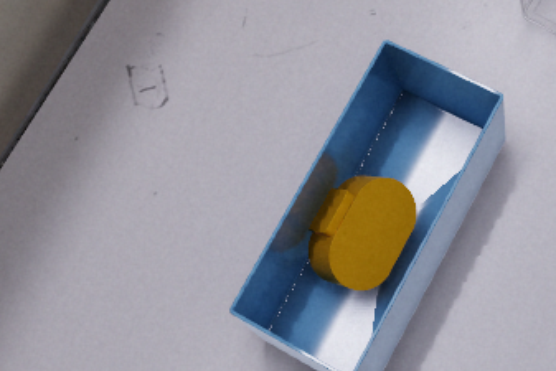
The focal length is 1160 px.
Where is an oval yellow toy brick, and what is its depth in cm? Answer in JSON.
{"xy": [345, 223], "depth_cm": 61.5}
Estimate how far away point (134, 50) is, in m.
0.724
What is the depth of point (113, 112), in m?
0.712
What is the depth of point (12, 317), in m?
0.675
